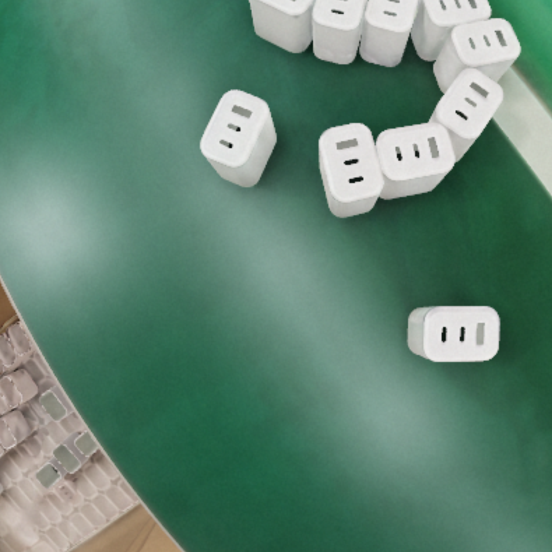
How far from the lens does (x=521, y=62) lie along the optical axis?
0.317 metres

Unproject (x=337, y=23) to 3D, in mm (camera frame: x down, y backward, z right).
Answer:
(-149, -275, 34)

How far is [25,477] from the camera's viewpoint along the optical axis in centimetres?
71.5

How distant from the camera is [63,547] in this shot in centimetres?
72.0

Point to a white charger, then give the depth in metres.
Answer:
(243, 157), 0.277 metres

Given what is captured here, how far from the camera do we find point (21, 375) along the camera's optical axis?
68.5cm

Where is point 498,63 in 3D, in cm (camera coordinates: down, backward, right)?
(-12.7, -27.0, 13.3)

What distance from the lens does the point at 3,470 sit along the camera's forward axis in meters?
0.716

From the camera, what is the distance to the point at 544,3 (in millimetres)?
316

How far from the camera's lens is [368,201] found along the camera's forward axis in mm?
284

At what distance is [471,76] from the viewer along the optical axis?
26.8 centimetres
